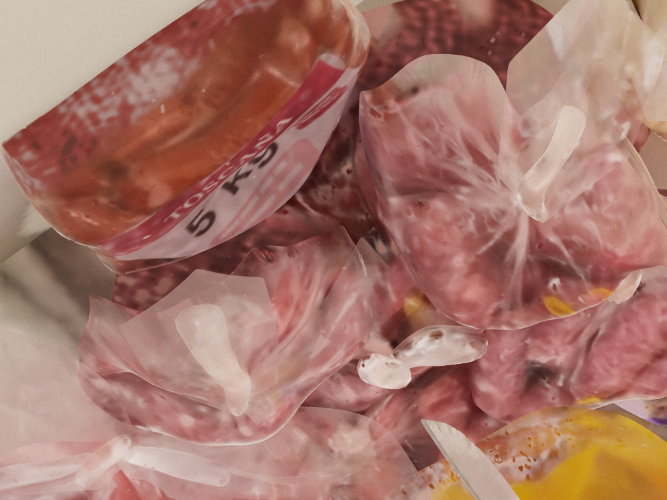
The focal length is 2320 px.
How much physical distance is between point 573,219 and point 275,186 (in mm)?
190

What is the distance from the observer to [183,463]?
150.0 cm

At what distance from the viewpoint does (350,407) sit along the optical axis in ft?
5.042

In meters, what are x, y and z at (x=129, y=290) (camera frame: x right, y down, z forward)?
(-0.132, 0.026, 1.511)

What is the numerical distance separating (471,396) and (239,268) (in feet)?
0.689

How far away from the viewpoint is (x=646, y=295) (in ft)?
4.936

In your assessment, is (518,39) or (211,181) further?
(518,39)

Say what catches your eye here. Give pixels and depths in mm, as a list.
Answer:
- white handled long knife [479,483]: 1055 mm
- red brown sausage bag [159,192]: 1367 mm

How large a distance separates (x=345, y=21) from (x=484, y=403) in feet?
0.971

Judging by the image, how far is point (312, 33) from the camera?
137.0 centimetres

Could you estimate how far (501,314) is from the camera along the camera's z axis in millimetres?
1458

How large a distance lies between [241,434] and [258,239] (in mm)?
126

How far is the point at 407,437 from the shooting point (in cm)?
156.8

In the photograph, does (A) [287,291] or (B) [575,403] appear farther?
(B) [575,403]

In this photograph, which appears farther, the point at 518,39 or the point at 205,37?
the point at 518,39

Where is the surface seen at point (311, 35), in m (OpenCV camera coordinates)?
(-0.013, -0.127, 1.370)

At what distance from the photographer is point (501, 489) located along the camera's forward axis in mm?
1076

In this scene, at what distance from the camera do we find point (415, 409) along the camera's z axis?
5.131ft
